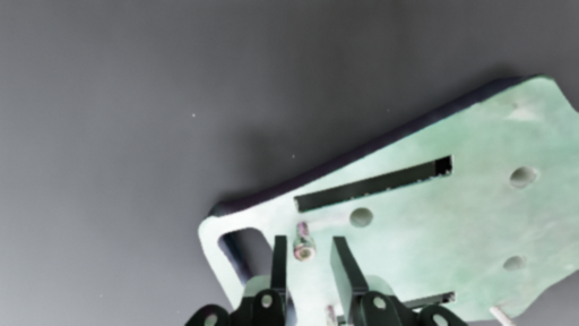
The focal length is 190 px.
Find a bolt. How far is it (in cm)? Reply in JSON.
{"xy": [304, 254], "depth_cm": 10.8}
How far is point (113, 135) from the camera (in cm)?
12.7
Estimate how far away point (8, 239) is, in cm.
15.2
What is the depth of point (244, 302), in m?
0.077
